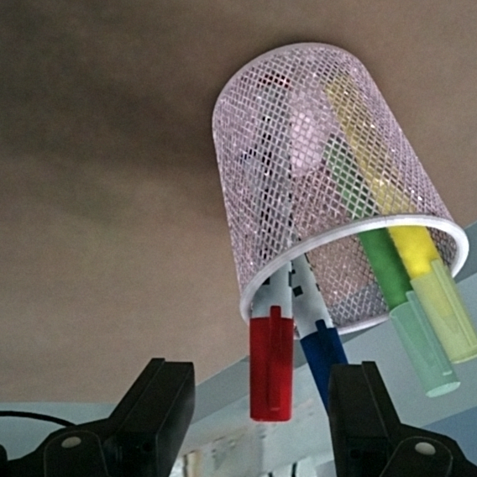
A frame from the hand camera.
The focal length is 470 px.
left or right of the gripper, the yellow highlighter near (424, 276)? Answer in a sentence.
From the hand's current position, the yellow highlighter near (424, 276) is to the right.
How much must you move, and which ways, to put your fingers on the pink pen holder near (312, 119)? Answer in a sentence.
Reaching the pink pen holder means the fingers travel 17 mm right, 93 mm up and 16 mm forward.
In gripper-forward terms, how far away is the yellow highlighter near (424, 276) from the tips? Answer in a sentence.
The forward distance from the fingertips along the gripper's pointing direction to the yellow highlighter near (424, 276) is 21 mm.
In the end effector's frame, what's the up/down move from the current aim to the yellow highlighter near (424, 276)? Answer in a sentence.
To bring the jaws onto the yellow highlighter near (424, 276) vertically in the wrist view, the gripper should travel 34 mm up.
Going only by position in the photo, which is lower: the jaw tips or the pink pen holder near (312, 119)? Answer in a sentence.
The jaw tips are lower in the photo.
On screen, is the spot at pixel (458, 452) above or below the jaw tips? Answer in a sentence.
The spot at pixel (458, 452) appears below the jaw tips in the camera image.
